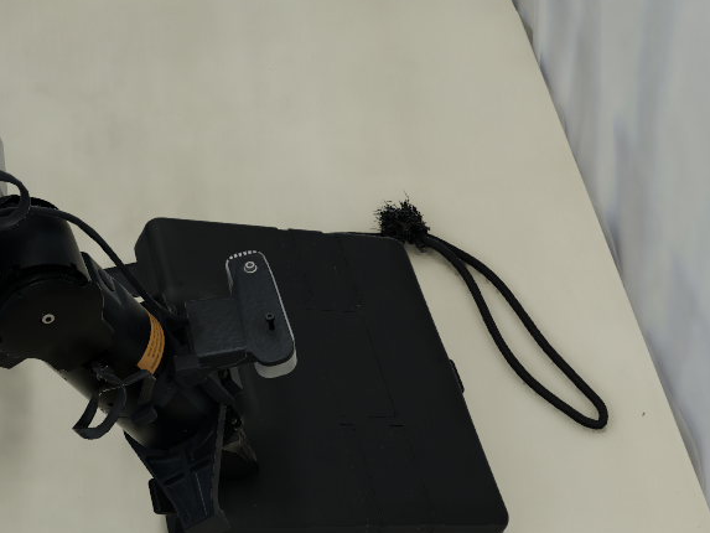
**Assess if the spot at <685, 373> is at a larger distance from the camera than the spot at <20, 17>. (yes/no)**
No

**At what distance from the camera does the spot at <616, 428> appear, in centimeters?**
108.2cm

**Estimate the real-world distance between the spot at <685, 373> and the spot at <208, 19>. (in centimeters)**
60.3cm

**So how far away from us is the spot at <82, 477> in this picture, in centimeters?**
106.9cm

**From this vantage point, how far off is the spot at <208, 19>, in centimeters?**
140.4cm

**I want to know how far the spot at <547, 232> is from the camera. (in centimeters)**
121.0cm

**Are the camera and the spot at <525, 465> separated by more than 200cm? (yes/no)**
No

